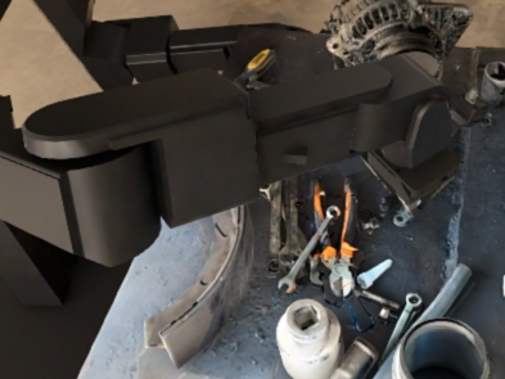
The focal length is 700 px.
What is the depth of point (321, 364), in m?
0.670
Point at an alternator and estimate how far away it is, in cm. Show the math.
Pixel: (369, 13)
Edge pixels: (334, 6), (468, 25)
Span in the image = √((468 - 334)² + (25 - 6)²) = 135 px
True span ≈ 16.7 cm
Depth = focal length · true span / span in the image = 700 · 16.7 / 135 = 86.6 cm
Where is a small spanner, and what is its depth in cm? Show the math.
Pixel: (291, 283)
Edge pixels: (287, 283), (339, 208)
Span in the image = √((339 - 287)² + (283 - 208)²) = 91 px
True span ≈ 10.6 cm
Depth = focal length · true span / span in the image = 700 · 10.6 / 91 = 81.5 cm
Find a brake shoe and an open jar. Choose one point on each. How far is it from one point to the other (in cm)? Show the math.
Brake shoe: at (194, 328), depth ≈ 70.4 cm
Open jar: at (436, 346), depth ≈ 65.7 cm
Gap in the image plane ≈ 23.5 cm
Depth gap = 70.4 - 65.7 = 4.7 cm
Total distance = √(gap in the image plane² + depth gap²) = √(23.5² + 4.7²) = 24.0 cm
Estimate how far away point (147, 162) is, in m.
0.528
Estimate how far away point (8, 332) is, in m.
1.310
